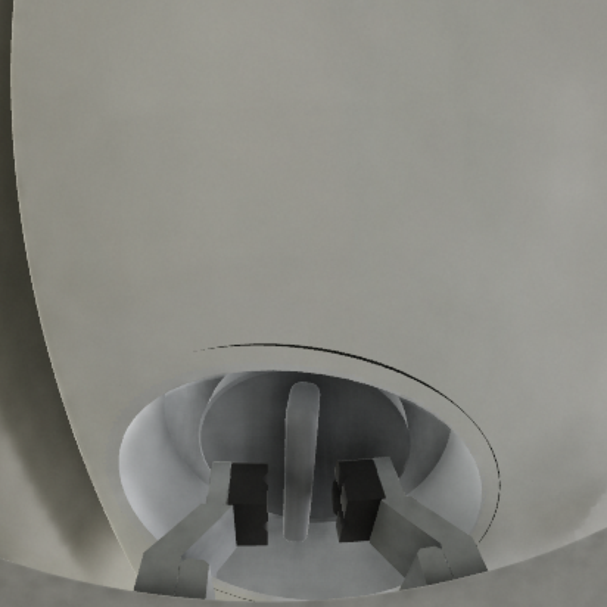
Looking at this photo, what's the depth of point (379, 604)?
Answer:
approx. 2.0 inches
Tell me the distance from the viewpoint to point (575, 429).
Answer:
approx. 2.9 inches
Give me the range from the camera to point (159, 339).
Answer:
approx. 2.9 inches
